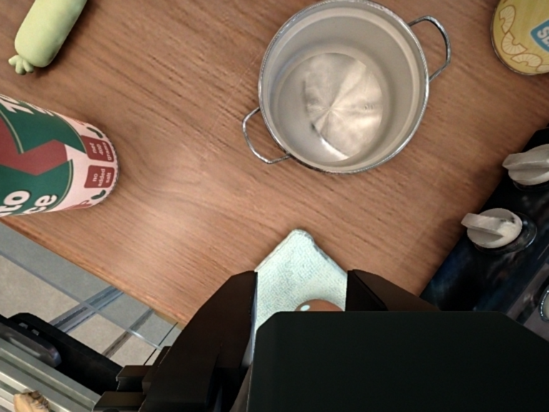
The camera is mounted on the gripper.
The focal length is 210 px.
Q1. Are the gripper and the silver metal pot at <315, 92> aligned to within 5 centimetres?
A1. Nope.

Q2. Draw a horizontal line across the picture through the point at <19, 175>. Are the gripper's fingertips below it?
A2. Yep.

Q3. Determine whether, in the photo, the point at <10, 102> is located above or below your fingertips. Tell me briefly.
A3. The point at <10, 102> appears above the fingertips in the photo.

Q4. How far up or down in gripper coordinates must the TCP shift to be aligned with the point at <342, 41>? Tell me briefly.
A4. It's 14.1 centimetres up.

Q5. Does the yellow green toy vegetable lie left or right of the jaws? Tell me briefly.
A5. Easy: left.

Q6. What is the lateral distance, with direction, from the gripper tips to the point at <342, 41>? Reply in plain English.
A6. 3.5 centimetres to the right to line up with the point at <342, 41>.

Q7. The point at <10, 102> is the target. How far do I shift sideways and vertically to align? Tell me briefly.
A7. 14.2 centimetres to the left and 8.6 centimetres up.

